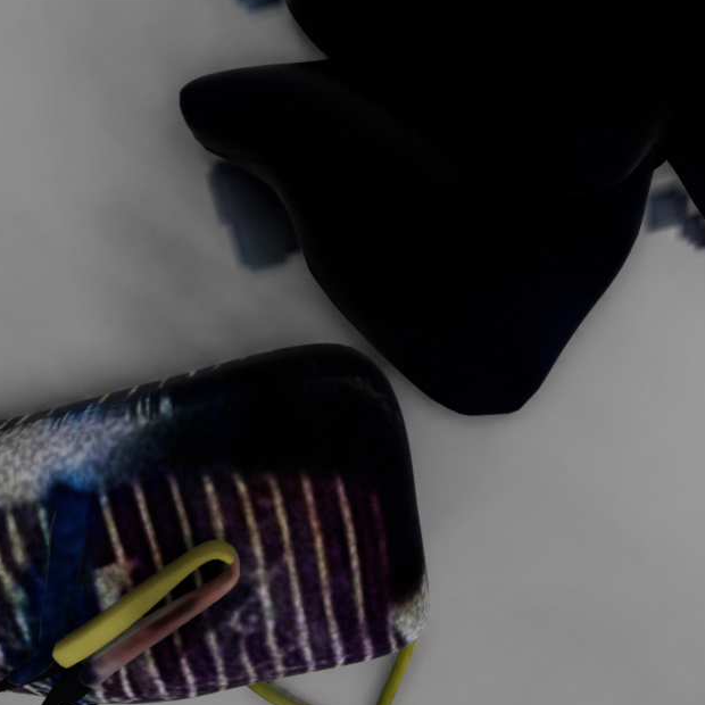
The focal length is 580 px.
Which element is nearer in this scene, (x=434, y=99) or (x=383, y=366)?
(x=434, y=99)

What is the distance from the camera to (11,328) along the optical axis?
236 mm

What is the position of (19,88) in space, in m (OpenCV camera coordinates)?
(-0.128, -0.099, 0.220)

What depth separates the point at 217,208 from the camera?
0.791 feet

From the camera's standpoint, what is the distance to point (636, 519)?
0.304 metres

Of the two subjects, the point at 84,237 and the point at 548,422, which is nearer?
the point at 84,237

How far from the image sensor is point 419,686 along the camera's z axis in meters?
0.309

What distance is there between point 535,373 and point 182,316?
0.156m

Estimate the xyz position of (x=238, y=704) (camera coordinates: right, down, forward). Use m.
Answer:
(-0.064, 0.199, 0.294)

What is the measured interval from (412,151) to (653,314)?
0.134 metres

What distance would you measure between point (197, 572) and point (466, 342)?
0.474 feet

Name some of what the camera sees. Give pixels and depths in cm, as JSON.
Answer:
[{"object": "purple striped pouch", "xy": [100, 495], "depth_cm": 18.6}]

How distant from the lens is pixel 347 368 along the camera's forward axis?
20.6 cm

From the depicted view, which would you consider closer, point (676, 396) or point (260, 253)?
point (260, 253)

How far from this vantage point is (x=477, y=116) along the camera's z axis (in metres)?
0.230

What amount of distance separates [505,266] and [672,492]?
0.495 feet

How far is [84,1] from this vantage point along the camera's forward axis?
0.219 m

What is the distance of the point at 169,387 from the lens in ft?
0.691
